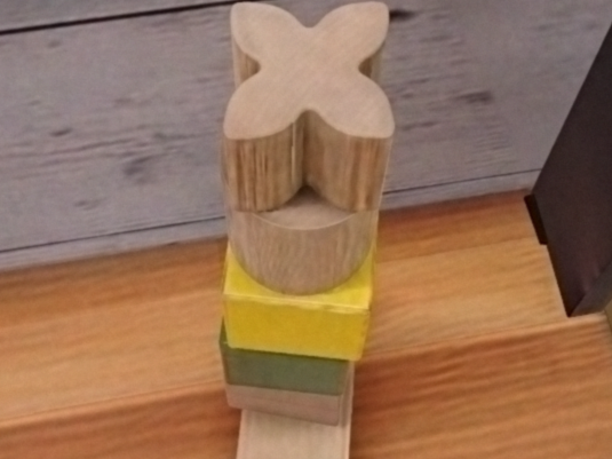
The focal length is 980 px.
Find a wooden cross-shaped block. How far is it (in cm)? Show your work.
Position in the image: (287, 66)
Endpoints: (226, 107), (389, 106)
Size in pixels = sqrt((389 - 226)**2 + (107 - 106)**2) = 163 px
True size ~ 2.3 cm
Distance = focal length * true size / size in pixels = 980 * 2.3 / 163 = 13.8 cm
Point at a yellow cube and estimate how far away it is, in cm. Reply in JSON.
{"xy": [260, 313], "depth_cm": 18.7}
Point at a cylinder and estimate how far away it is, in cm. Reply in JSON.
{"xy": [299, 255], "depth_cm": 16.6}
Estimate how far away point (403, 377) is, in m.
0.295
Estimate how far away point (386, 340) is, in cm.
30.0
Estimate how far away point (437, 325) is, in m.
0.303
